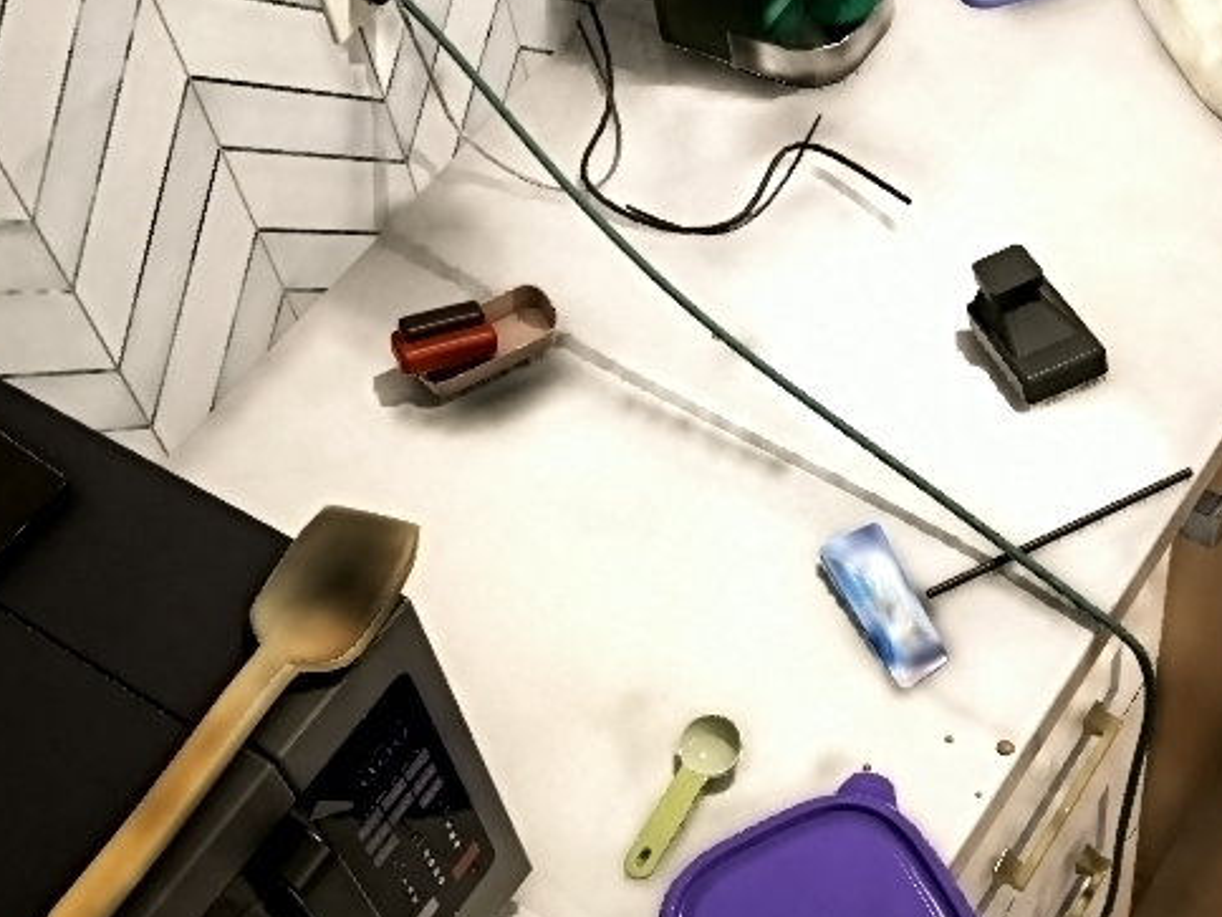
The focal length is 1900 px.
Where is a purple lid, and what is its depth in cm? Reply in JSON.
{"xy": [791, 915], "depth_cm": 113.0}
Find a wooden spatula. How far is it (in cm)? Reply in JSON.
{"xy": [332, 615], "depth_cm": 90.5}
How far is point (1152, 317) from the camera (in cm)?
135.7
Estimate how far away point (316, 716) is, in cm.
89.2
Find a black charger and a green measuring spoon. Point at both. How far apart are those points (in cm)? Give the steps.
Black charger: at (1054, 339), depth ≈ 132.3 cm
Green measuring spoon: at (715, 736), depth ≈ 121.0 cm
Gap in the image plane ≈ 35.5 cm
Depth gap = 132.3 − 121.0 = 11.3 cm
Distance = √(gap in the image plane² + depth gap²) = √(35.5² + 11.3²) = 37.3 cm
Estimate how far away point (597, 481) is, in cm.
135.8
